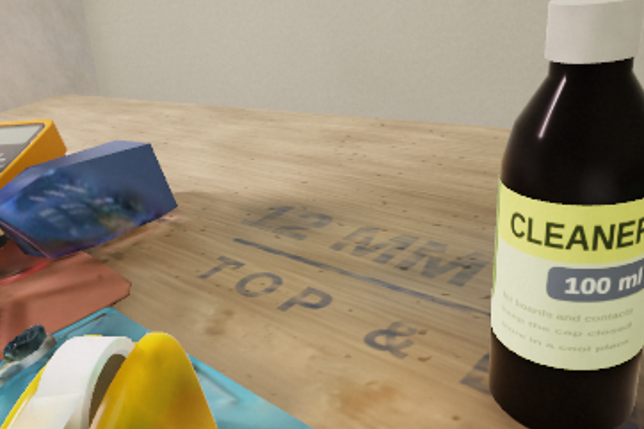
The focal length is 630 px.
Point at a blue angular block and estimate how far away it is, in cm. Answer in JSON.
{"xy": [112, 180], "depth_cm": 46.9}
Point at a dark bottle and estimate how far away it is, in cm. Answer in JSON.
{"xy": [582, 356], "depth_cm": 21.4}
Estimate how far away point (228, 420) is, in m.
0.260
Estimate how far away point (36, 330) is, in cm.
32.7
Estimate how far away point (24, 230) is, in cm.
42.4
